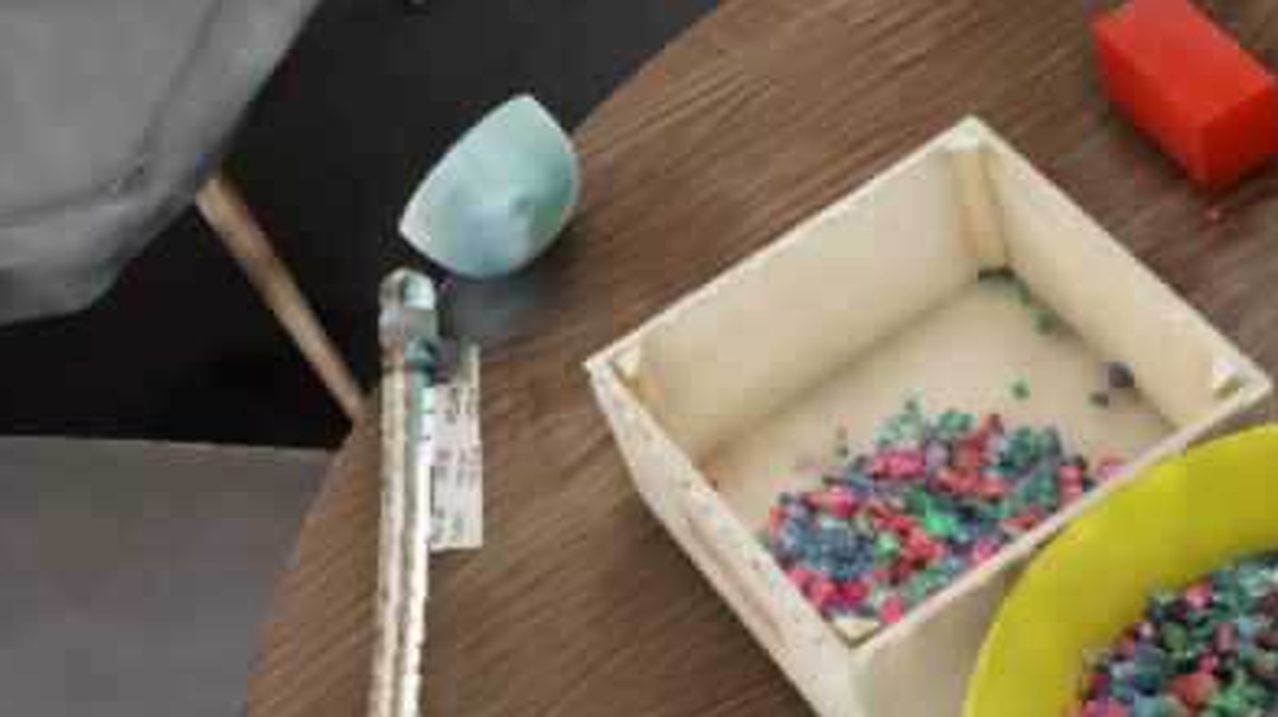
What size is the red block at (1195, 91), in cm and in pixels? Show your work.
Physical span ≈ 6.5 cm
Endpoints: (1112, 12), (1266, 159)
Span in the image = √((1266 - 1112)² + (159 - 12)²) = 213 px
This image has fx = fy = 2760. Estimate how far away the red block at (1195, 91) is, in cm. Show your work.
Distance from the camera = focal length × physical span / span in the image = 2760 × 6.5 / 213 = 84.2 cm
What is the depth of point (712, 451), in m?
0.792
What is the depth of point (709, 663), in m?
0.749
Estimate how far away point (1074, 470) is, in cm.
74.8
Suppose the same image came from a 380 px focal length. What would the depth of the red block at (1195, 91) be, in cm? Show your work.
Distance from the camera = focal length × physical span / span in the image = 380 × 6.5 / 213 = 11.6 cm
